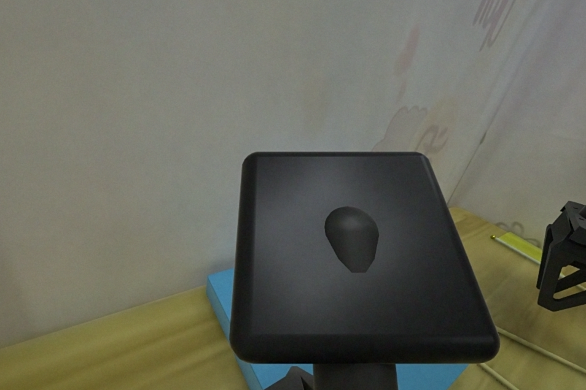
Estimate the gripper-frame move that brings the fingertips to the spot at pixel (94, 330).
1) left 172 mm, up 1 mm, forward 67 mm
2) right 172 mm, up 1 mm, forward 67 mm

1)

